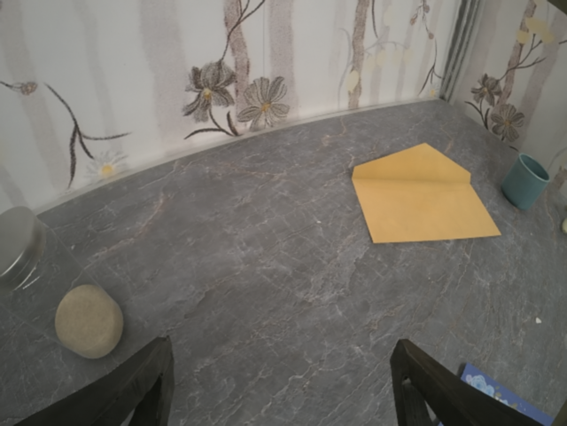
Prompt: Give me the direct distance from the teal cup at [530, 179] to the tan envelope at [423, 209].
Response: 22 centimeters

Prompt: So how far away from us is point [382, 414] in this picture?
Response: 18 centimeters

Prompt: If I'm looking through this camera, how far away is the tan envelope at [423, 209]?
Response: 34 centimeters

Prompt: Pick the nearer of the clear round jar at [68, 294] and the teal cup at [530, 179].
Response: the clear round jar

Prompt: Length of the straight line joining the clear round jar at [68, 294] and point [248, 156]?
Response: 30 centimeters

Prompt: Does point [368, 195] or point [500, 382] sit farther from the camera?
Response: point [368, 195]

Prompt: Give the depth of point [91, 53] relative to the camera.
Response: 26 centimeters

